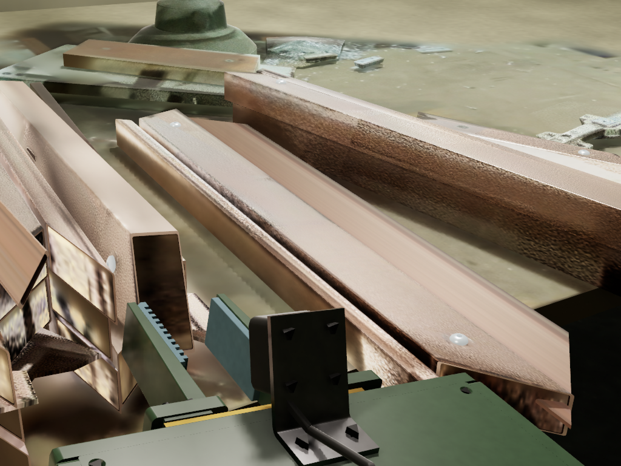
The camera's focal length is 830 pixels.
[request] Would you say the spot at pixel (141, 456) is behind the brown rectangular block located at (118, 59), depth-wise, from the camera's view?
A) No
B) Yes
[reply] A)
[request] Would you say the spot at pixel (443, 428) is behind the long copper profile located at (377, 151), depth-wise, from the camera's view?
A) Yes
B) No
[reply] B)
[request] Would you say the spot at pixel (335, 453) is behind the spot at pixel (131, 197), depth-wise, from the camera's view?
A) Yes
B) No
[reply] B)
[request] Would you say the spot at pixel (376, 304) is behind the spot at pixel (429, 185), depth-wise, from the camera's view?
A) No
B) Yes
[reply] A)
